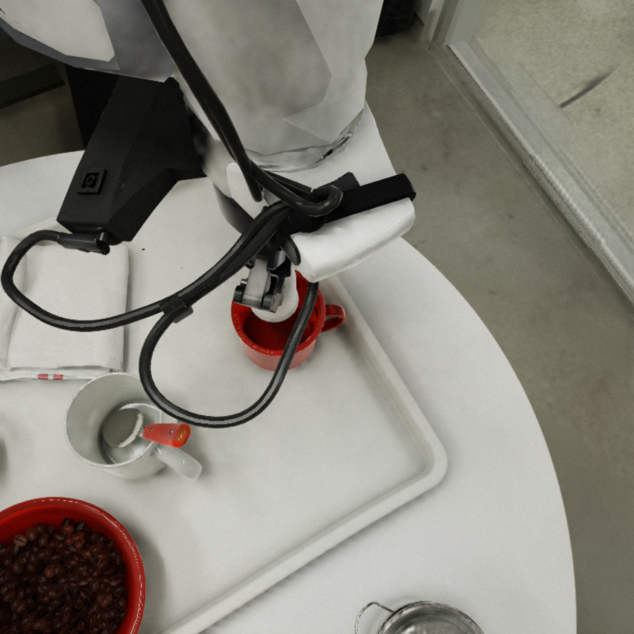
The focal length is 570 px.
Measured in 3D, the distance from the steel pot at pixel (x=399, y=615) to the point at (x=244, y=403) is 0.25 metres.
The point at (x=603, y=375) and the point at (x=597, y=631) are 0.58 metres apart.
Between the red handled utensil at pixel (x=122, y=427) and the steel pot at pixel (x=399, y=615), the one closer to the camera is the steel pot.
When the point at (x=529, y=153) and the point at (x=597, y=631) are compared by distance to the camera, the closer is the point at (x=597, y=631).
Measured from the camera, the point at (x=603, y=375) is 1.44 metres away.
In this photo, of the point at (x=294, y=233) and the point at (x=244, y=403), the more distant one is the point at (x=244, y=403).
